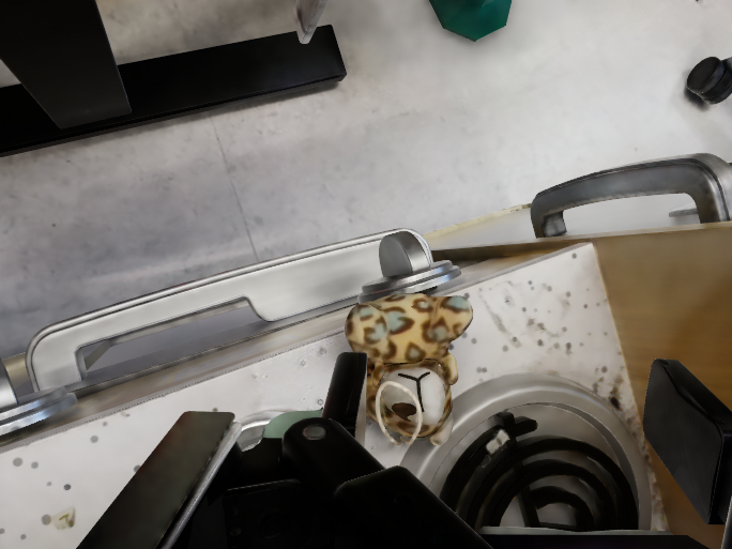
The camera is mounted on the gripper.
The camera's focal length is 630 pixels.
Question: Would a move to the left bring the gripper in line with the oven knob located at (412, 263)?
Answer: yes

Question: which one closer to gripper, the surface at (75, 13) or the toy leopard located at (405, 335)?
Answer: the toy leopard located at (405, 335)

Question: Distance and direction, both horizontal and vertical, from the gripper's aim to the surface at (699, 524) in cm?
Answer: 11.2 centimetres to the right, 12.5 centimetres down

Question: How far must the jaws travel forward to reach the level of the oven knob located at (412, 263) in cm?
Answer: roughly 14.1 centimetres

